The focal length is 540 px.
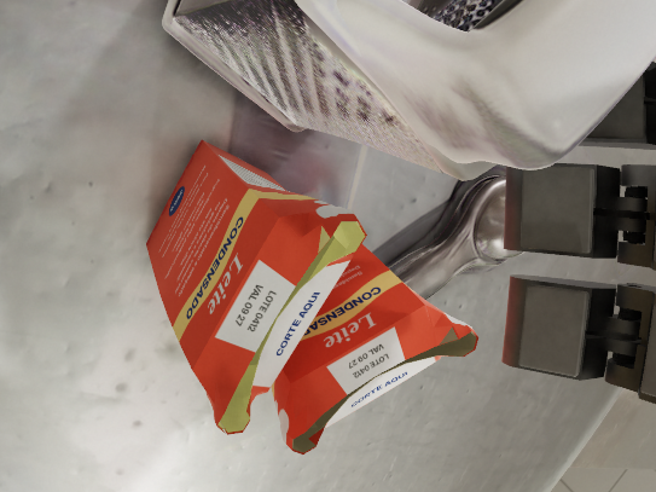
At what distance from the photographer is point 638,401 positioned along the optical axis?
0.641 meters

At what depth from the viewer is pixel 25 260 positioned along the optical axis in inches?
10.43

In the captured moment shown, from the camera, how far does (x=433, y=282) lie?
1.180 ft

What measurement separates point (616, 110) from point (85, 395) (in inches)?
12.69

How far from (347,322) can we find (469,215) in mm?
160

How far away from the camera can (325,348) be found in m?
0.223

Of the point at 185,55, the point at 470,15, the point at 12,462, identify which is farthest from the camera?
the point at 12,462

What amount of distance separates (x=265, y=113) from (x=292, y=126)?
1.01 inches

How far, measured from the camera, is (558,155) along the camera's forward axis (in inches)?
4.20

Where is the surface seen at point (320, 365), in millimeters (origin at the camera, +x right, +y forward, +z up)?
(-3, 217, -49)

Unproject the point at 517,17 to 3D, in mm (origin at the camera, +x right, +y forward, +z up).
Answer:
(36, 94, 45)

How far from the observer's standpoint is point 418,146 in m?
0.159

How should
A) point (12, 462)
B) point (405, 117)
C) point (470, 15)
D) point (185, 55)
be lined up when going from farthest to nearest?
point (12, 462) → point (185, 55) → point (470, 15) → point (405, 117)

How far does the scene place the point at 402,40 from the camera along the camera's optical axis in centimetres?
10.8

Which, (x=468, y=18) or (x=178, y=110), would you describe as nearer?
(x=468, y=18)

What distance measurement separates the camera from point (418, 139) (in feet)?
0.505

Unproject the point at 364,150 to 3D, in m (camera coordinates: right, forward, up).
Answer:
(0.022, 0.325, 0.058)

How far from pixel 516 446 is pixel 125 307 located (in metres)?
0.443

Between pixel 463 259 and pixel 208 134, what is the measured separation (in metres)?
0.190

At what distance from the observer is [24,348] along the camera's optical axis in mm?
282
